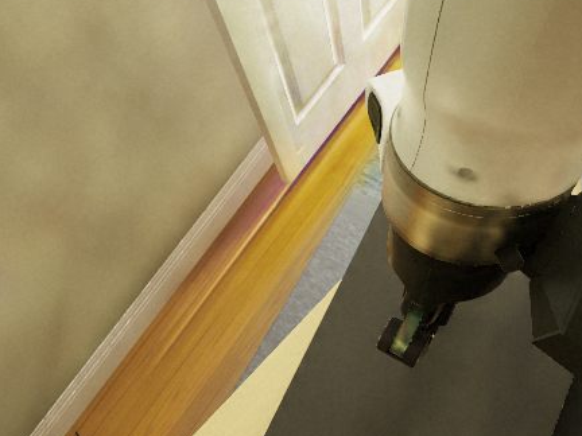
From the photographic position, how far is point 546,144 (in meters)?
0.192

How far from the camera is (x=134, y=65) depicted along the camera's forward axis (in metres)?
1.145

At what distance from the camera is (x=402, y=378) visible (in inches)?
18.42

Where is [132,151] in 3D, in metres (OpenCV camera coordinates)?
(-0.385, -0.155, 1.248)

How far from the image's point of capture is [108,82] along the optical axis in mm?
1108

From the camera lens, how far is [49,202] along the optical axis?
1.108m

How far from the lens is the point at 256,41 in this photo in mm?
1241

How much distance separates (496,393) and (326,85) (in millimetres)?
1290

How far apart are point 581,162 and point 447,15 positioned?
0.090 m

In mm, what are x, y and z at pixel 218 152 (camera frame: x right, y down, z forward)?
(-217, -185, 1536)

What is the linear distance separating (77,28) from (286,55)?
53.8cm

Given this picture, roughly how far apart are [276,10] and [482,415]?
106.1cm

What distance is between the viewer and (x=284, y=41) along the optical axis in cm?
133.2

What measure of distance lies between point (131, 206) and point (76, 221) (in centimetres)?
16.5

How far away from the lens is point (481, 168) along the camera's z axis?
206 mm

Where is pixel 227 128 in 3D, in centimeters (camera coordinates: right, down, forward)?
(-19.0, -25.1, 151.6)

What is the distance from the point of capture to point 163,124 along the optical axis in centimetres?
129.6
